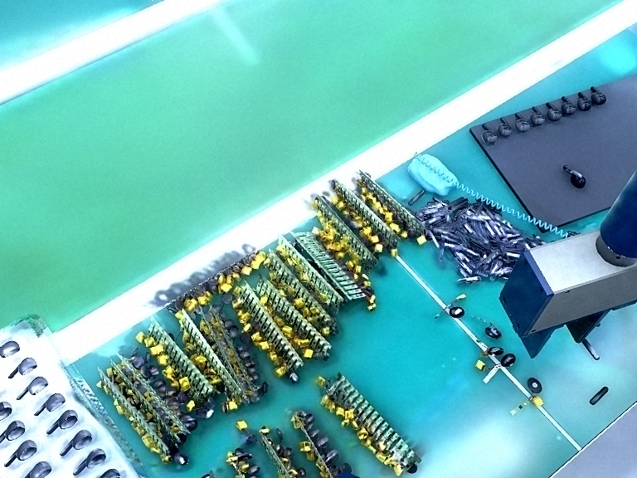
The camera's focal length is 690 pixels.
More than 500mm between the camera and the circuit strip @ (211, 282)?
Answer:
Yes
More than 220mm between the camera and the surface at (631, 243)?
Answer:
Yes
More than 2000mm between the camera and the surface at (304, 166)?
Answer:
No
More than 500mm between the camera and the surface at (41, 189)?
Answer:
Yes
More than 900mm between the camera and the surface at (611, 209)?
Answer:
No
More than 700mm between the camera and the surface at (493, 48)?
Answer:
Yes
